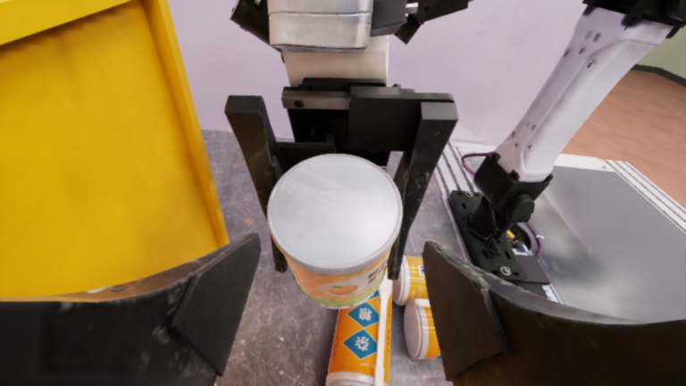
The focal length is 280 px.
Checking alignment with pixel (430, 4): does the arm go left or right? right
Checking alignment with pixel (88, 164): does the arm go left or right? left
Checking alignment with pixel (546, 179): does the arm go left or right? right
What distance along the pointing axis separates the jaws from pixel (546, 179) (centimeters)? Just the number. 21.5
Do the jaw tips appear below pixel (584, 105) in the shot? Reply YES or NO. YES
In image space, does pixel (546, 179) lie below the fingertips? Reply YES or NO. NO
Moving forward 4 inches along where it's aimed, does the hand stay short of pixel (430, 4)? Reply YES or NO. YES
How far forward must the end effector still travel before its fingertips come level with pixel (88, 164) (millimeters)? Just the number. 32
